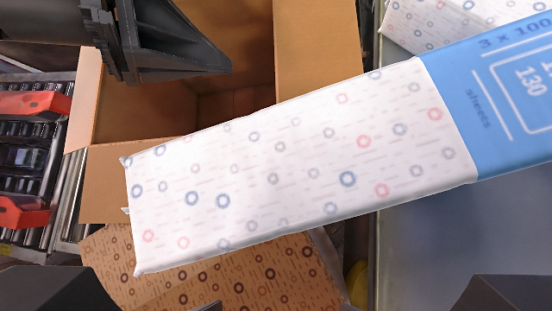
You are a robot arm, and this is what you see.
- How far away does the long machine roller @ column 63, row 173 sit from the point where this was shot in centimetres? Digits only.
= 77.7
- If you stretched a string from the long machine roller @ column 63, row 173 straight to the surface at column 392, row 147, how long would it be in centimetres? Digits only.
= 105.6
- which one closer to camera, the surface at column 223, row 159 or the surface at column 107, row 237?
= surface at column 223, row 159
